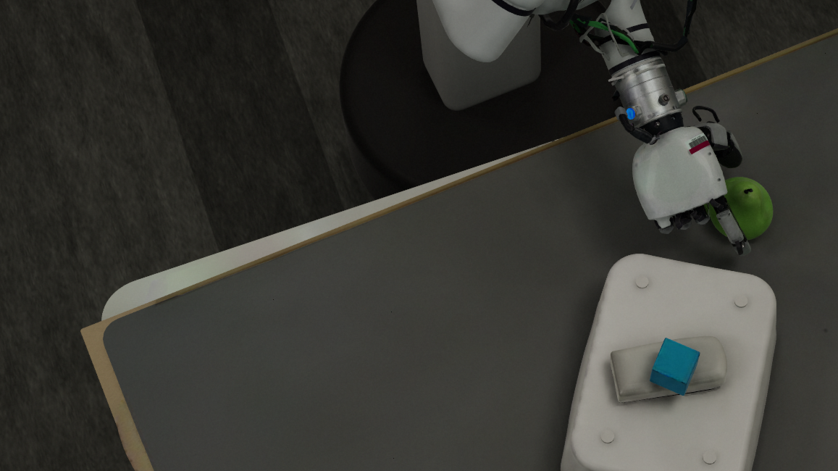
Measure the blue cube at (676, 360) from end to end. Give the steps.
Physical size: about 5.2 cm
Edge pixels: (665, 388), (683, 344)
Apparent size = sqrt((683 - 665)^2 + (388 - 344)^2) = 48 px
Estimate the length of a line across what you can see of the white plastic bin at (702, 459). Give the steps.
Physical size: about 20.0 cm
Edge pixels: (579, 371), (763, 408)
Apparent size = sqrt((763 - 579)^2 + (408 - 371)^2) = 188 px
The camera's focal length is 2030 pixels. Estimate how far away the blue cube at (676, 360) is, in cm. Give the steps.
Depth = focal length * physical size / apparent size = 2030 * 5.2 / 48 = 219.9 cm
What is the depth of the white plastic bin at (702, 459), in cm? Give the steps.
Depth = focal length * physical size / apparent size = 2030 * 20.0 / 188 = 216.0 cm
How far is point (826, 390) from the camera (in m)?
2.240
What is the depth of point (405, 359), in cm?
227.8
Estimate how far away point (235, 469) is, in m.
2.232
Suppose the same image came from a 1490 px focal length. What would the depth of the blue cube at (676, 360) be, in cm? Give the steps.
Depth = focal length * physical size / apparent size = 1490 * 5.2 / 48 = 161.4 cm
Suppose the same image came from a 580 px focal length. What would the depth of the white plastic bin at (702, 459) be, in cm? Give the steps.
Depth = focal length * physical size / apparent size = 580 * 20.0 / 188 = 61.7 cm
